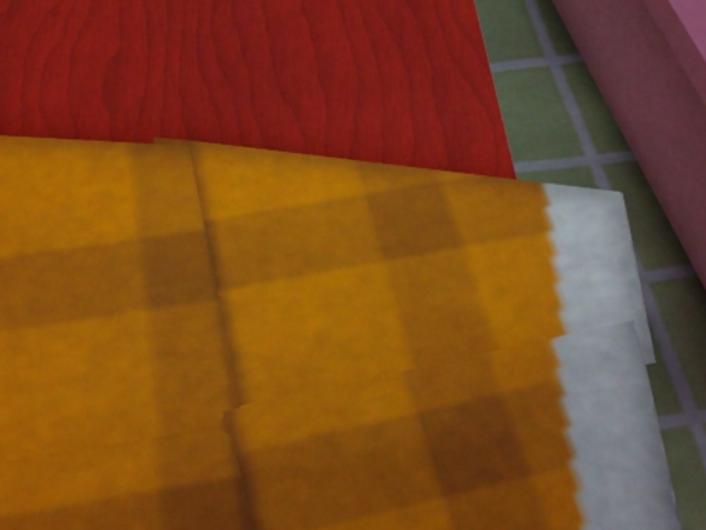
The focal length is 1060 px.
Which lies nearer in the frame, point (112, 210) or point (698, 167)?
point (112, 210)

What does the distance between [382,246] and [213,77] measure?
5.0cm

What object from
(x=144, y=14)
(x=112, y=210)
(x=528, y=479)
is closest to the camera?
(x=528, y=479)

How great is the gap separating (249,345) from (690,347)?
0.454 feet

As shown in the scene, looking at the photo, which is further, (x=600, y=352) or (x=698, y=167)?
(x=698, y=167)

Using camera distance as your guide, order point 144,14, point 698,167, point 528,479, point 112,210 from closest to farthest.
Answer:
point 528,479, point 112,210, point 144,14, point 698,167

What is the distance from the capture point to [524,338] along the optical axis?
0.557 ft

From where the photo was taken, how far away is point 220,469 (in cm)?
15.6

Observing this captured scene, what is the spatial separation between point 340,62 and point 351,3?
16 millimetres

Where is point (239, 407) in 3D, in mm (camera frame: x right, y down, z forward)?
(-17, 22, 161)

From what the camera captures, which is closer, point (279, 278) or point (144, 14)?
point (279, 278)

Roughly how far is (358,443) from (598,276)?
50mm

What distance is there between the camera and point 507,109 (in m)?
0.298

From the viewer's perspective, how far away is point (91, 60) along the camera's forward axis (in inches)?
7.88

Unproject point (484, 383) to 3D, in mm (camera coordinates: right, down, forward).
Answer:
(20, 18, 165)

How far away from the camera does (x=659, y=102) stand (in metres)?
0.270

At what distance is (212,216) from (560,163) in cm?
13.8

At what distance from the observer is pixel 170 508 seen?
0.501ft

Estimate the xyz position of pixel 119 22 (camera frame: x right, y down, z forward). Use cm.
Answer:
(-4.6, -4.7, 20.5)

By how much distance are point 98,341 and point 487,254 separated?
6.5 centimetres

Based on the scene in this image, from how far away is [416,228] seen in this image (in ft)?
0.588

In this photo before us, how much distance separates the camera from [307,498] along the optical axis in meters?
0.155

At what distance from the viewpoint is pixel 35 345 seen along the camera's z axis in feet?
0.540
